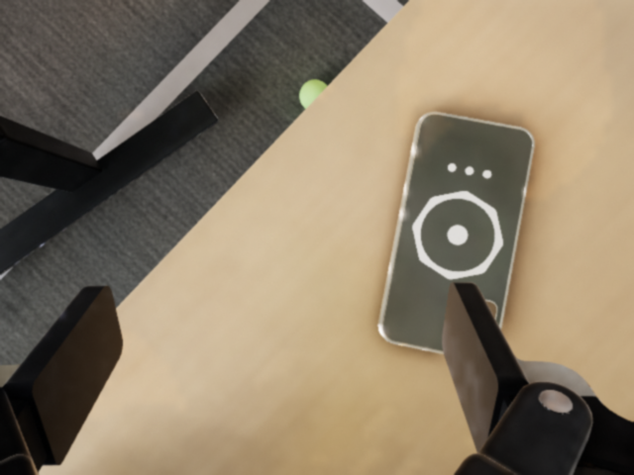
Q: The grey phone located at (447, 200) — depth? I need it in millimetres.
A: 306 millimetres
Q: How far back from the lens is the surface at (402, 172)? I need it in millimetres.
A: 318 millimetres
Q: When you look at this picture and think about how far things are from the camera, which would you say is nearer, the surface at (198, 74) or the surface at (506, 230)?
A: the surface at (506, 230)
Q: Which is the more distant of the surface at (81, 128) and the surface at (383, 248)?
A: the surface at (81, 128)
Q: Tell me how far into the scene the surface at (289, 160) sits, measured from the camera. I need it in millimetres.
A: 321 millimetres
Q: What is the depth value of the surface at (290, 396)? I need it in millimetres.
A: 315 millimetres
